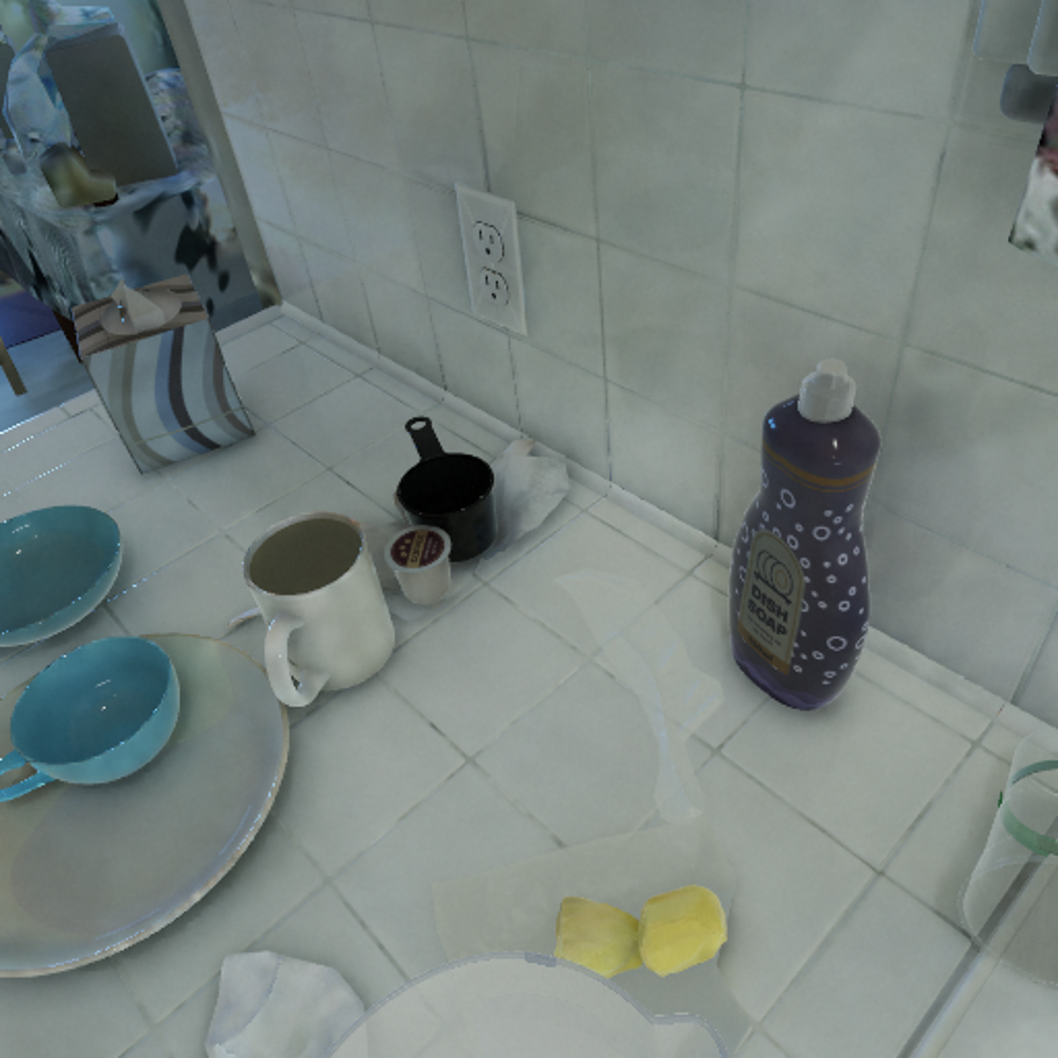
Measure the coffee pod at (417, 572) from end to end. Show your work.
Real size ≈ 5.9 cm
Opposite edges: (417, 524), (417, 602)
Size in pixels = 602 - 524 = 78 px
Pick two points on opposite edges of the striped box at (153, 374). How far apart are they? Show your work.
Real size ≈ 11.3 cm
Opposite edges: (99, 397), (221, 348)
Size in pixels = √((221 - 99)² + (397 - 348)²) = 131 px
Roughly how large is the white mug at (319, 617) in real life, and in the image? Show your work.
Real size ≈ 12.5 cm
Opposite edges: (289, 517), (341, 687)
Size in pixels = √((341 - 289)² + (687 - 517)²) = 178 px
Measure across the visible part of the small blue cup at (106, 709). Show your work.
Real size ≈ 10.4 cm
Opposite edges: (10, 727), (179, 696)
Size in pixels = √((179 - 10)² + (727 - 696)²) = 172 px
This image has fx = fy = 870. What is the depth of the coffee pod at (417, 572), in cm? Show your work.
Depth = focal length × real size / size in pixels = 870 × 5.9 / 78 = 65.8 cm
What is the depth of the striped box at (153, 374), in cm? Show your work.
Depth = focal length × real size / size in pixels = 870 × 11.3 / 131 = 75.0 cm
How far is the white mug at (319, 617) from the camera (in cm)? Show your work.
Depth = focal length × real size / size in pixels = 870 × 12.5 / 178 = 61.1 cm
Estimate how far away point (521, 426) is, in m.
0.795
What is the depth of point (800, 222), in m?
0.468
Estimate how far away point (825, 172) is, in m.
0.442
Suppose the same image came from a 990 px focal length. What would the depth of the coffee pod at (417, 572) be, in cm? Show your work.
Depth = focal length × real size / size in pixels = 990 × 5.9 / 78 = 74.9 cm
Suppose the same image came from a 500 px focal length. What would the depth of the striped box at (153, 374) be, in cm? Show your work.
Depth = focal length × real size / size in pixels = 500 × 11.3 / 131 = 43.1 cm
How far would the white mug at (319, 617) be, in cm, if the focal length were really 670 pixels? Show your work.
Depth = focal length × real size / size in pixels = 670 × 12.5 / 178 = 47.1 cm
